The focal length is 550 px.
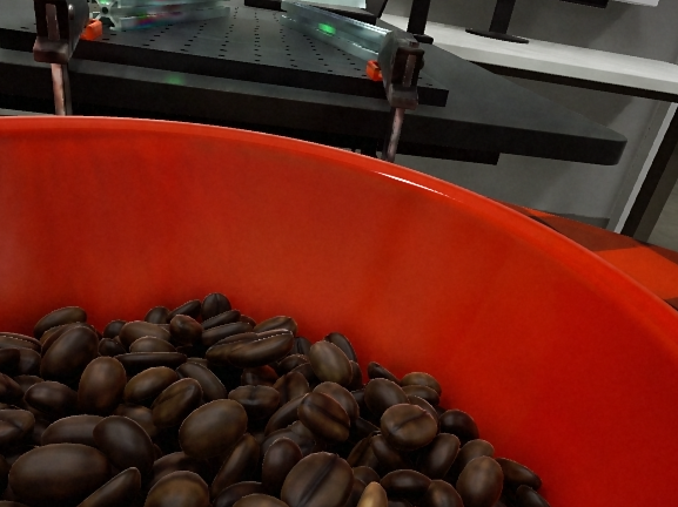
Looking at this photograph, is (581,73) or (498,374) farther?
(581,73)

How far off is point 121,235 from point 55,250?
0.050 feet

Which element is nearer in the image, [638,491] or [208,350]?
[638,491]

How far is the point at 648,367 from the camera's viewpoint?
0.281 feet

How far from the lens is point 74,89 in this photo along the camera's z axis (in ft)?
1.092

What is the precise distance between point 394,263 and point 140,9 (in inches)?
16.19

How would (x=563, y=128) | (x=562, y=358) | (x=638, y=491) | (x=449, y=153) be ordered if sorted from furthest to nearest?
(x=449, y=153) > (x=563, y=128) > (x=562, y=358) > (x=638, y=491)

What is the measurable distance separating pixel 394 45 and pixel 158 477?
314mm

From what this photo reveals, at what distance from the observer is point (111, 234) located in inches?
5.27

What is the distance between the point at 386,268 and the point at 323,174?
2.9cm

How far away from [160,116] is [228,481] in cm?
38.4

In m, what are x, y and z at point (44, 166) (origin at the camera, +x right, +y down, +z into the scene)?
(-0.067, -0.020, 0.124)

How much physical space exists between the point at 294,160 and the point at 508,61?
1279 mm

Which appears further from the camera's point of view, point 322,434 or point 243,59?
point 243,59

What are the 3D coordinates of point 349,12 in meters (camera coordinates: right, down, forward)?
(0.019, -0.435, 0.996)

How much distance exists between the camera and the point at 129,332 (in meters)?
0.112

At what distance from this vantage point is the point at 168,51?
36.6 cm

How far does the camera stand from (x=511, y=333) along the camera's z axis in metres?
0.112

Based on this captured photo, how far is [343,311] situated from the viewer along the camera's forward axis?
13.7cm

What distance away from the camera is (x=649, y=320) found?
0.089 m

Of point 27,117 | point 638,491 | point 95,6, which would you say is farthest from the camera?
point 95,6

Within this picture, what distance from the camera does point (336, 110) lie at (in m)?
0.361

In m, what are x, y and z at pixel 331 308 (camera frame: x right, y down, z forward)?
(-0.002, 0.014, 0.138)
